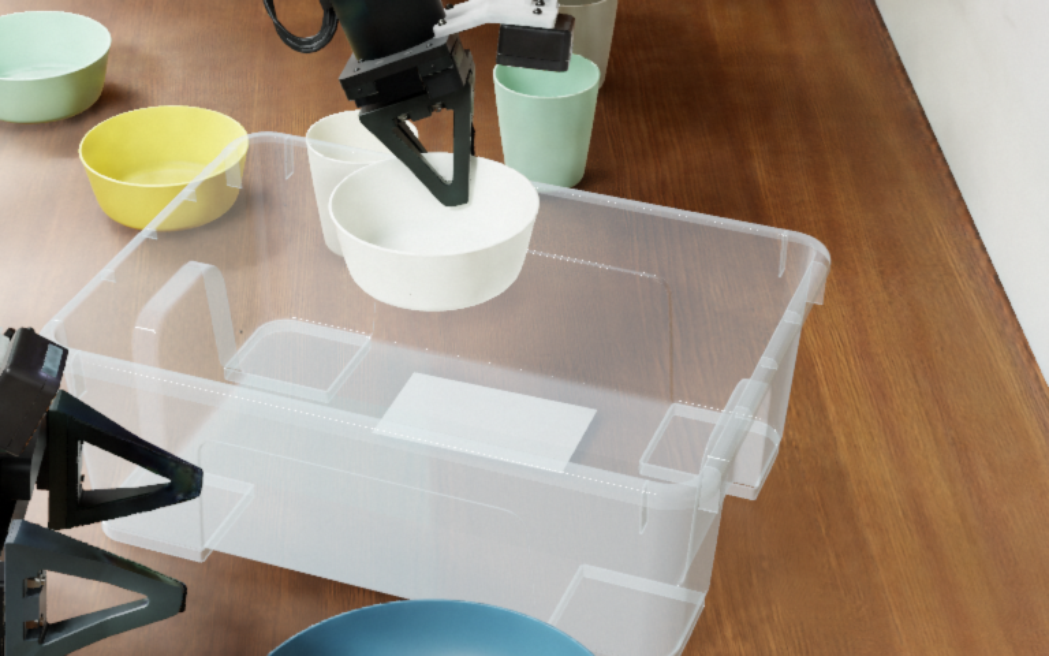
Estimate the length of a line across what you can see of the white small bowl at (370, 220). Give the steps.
Real size ≈ 10.7 cm
Opposite edges: (337, 235), (530, 232)
Size in the image = √((530 − 337)² + (235 − 232)²) = 193 px
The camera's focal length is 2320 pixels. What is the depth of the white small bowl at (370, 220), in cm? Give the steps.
Depth = focal length × real size / size in the image = 2320 × 10.7 / 193 = 128.6 cm
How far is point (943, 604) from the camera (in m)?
1.293
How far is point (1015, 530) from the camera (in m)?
1.350
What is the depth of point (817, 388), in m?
1.471
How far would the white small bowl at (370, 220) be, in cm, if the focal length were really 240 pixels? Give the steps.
Depth = focal length × real size / size in the image = 240 × 10.7 / 193 = 13.3 cm
